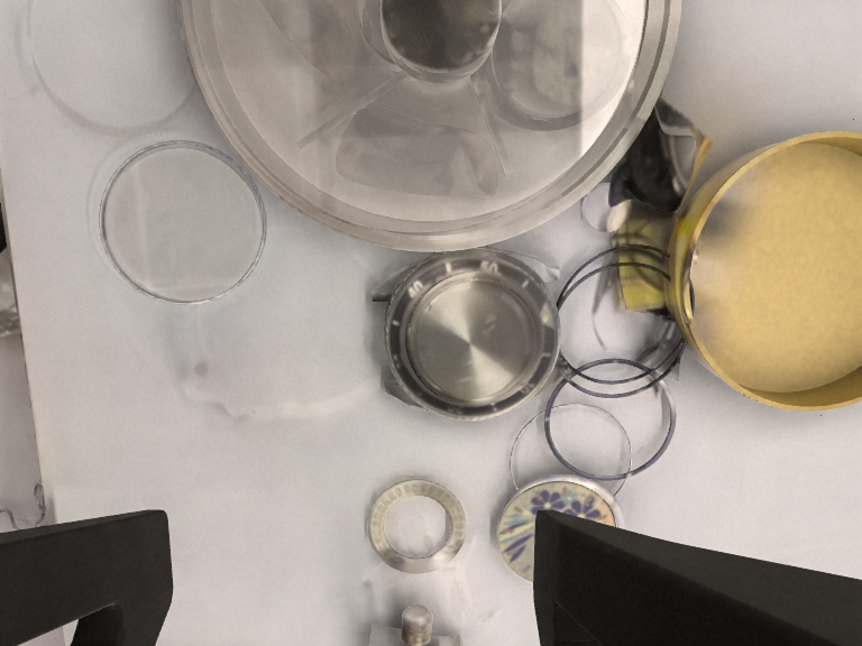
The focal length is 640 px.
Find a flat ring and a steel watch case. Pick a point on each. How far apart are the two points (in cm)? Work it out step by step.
Flat ring: pixel (401, 488), depth ≈ 15.2 cm
Steel watch case: pixel (441, 334), depth ≈ 13.6 cm
Offset in the image plane ≈ 3.8 cm
Depth offset = 15.2 − 13.6 = 1.6 cm
Total distance = √(offset in the image plane² + depth offset²) = √(3.8² + 1.6²) = 4.1 cm
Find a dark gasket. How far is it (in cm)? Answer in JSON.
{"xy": [556, 390], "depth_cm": 14.8}
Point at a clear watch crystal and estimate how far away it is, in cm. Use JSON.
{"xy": [205, 211], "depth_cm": 13.9}
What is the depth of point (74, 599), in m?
0.069
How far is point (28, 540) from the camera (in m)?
0.062
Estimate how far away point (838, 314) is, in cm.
14.5
